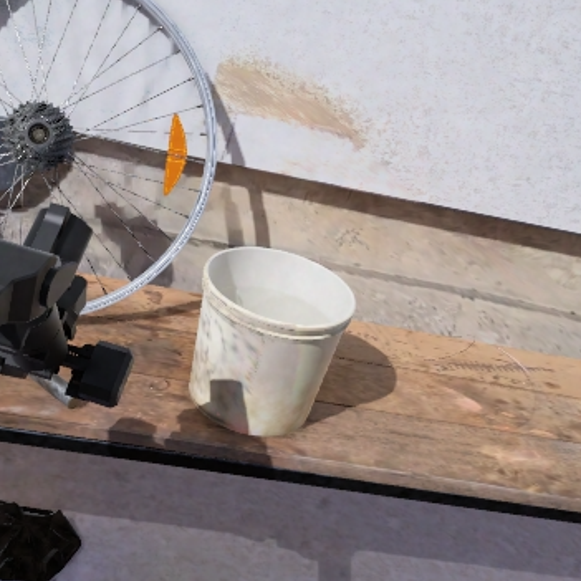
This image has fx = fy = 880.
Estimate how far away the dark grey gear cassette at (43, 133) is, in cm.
133.3
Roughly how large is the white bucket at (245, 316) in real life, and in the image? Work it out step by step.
Physical span ≈ 28.6 cm
Opposite edges: (258, 435), (285, 251)
Span in pixels = √((285 − 258)² + (435 − 251)²) = 186 px
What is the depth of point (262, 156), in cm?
155.2
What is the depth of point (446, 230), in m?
1.69
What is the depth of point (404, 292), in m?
1.75
